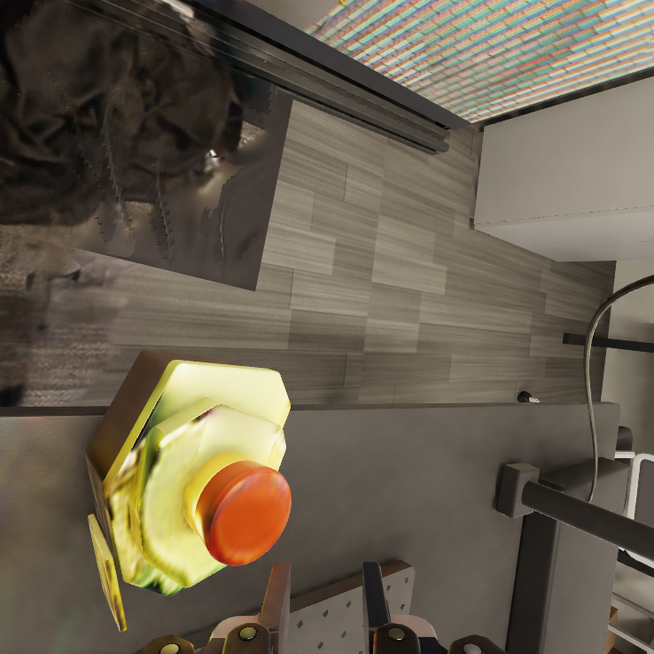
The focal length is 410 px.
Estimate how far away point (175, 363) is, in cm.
19.9
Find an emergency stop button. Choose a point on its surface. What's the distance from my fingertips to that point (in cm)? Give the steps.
Where the fingertips would meet: pixel (326, 590), depth ≈ 15.2 cm
Emergency stop button: pixel (151, 480), depth ≈ 17.6 cm
Forward = object depth - fingertip depth = 17.6 - 15.2 = 2.4 cm
Right of the fingertips ≈ -7.5 cm
Down from the fingertips ≈ -3.1 cm
Distance = √(forward² + right² + down²) = √(2.4² + (-7.5)² + (-3.1)²) = 8.5 cm
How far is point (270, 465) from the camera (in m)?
0.21
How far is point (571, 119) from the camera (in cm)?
153.5
